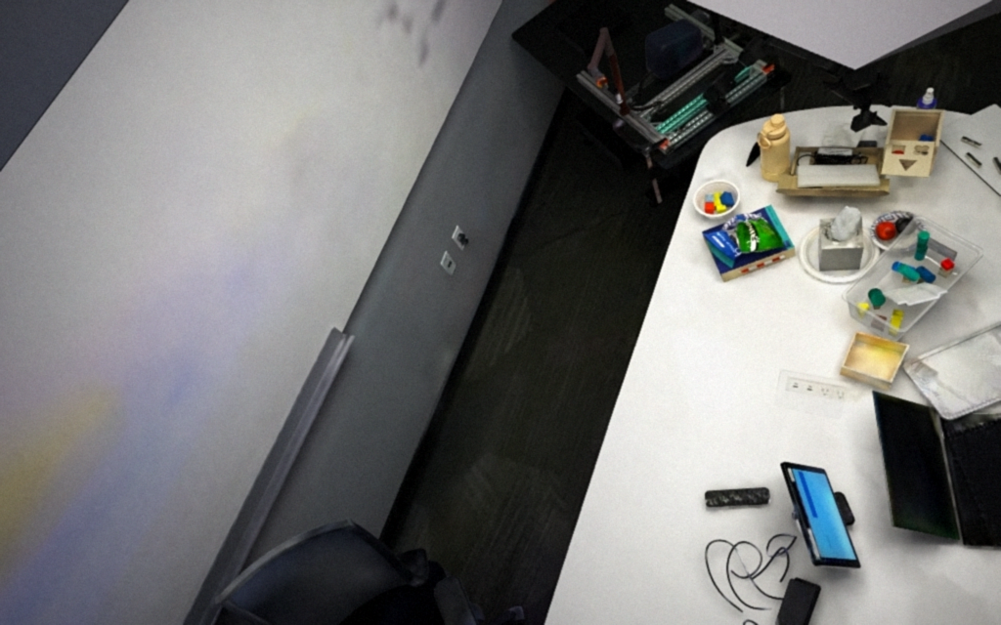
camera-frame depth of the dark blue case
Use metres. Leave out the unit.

2.52

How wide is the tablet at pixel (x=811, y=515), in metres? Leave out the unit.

0.14

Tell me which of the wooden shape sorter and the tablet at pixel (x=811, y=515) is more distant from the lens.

wooden shape sorter

